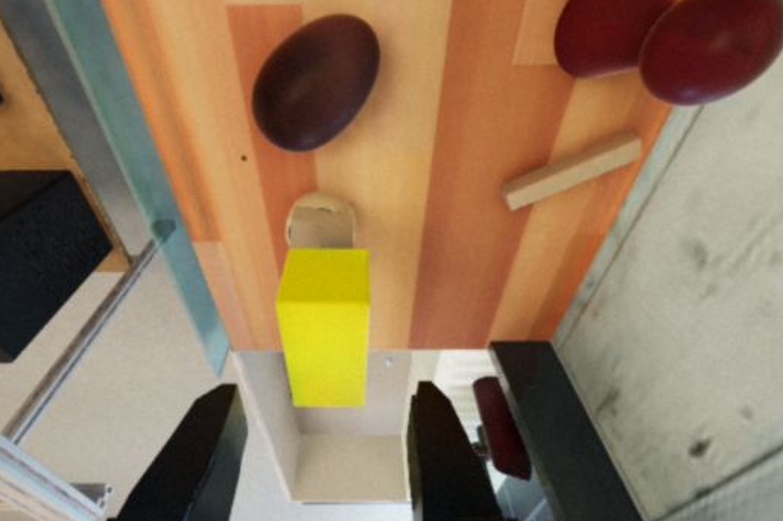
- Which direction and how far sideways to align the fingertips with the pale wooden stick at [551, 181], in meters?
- 0.106 m right or so.
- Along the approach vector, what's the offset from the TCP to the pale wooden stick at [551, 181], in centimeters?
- Estimated 10.1 cm.
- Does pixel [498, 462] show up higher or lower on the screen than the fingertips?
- Pixel [498, 462] is lower in the picture.
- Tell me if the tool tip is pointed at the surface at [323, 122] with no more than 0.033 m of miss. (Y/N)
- N
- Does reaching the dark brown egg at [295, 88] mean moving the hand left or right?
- Left, I think.
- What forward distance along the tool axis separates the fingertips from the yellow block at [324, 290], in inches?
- I'd say 0.7 in.
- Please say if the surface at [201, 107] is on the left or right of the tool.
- It's left for the surface at [201, 107].
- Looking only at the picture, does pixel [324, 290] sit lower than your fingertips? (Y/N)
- N.
